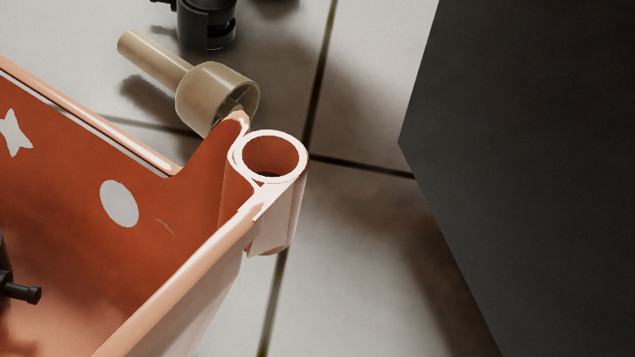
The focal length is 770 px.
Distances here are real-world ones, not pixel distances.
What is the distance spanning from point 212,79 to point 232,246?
0.609 ft

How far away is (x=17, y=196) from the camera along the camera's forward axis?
1.226 feet

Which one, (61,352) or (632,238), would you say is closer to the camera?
(632,238)

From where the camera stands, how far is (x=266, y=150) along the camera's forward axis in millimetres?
271

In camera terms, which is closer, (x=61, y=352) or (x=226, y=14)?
(x=61, y=352)

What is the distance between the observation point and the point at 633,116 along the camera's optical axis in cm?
21.4

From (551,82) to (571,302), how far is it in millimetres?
73

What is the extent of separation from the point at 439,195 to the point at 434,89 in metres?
0.047

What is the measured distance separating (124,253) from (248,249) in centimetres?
10.6

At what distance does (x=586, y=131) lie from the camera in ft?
0.771

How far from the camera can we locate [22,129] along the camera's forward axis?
1.146ft

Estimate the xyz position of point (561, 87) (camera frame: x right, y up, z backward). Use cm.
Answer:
(7.8, 2.9, -24.4)

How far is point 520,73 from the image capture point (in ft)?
0.870

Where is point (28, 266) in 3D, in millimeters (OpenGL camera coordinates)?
(-134, -41, -357)

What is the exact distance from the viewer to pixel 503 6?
10.64 inches

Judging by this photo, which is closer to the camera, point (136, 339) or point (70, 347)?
point (136, 339)

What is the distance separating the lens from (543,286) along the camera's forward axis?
0.269m
